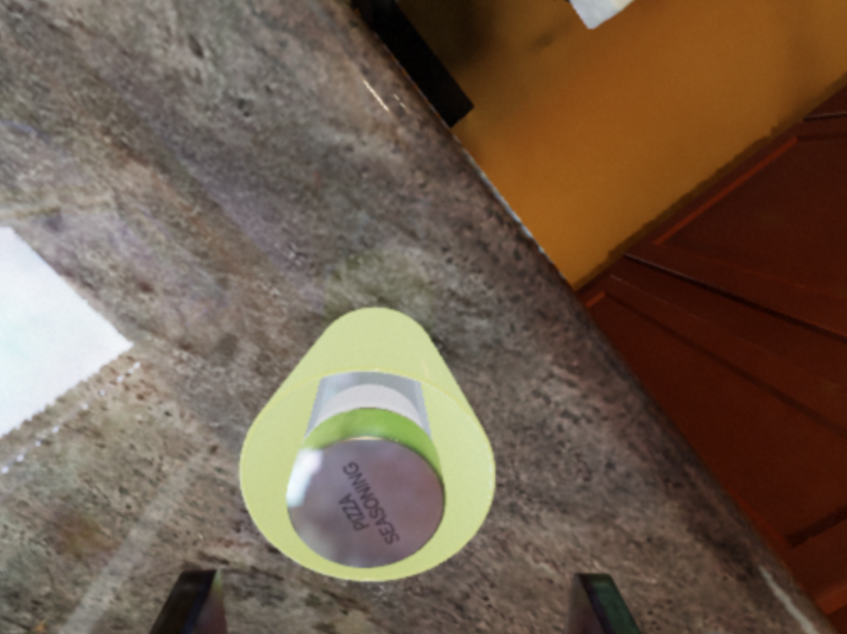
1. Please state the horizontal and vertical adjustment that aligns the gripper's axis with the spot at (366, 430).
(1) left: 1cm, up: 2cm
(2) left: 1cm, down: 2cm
(1) left: 1cm, up: 2cm
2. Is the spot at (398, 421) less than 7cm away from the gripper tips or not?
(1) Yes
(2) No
(1) Yes
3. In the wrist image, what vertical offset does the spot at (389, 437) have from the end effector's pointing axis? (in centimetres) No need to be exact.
Up: 2cm
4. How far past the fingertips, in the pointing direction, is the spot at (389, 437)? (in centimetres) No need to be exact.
2cm
